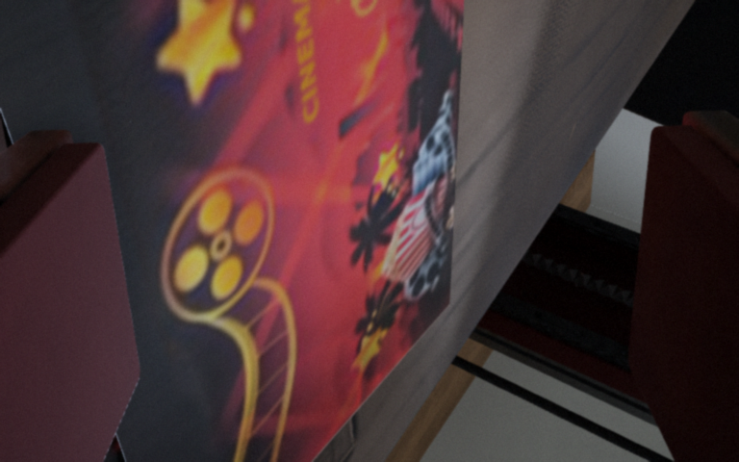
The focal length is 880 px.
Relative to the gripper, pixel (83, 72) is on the left.
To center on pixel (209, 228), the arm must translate left.
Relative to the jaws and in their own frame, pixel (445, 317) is 2 centimeters to the right, 9 centimeters down and 15 centimeters forward.
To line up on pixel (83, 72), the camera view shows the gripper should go up.
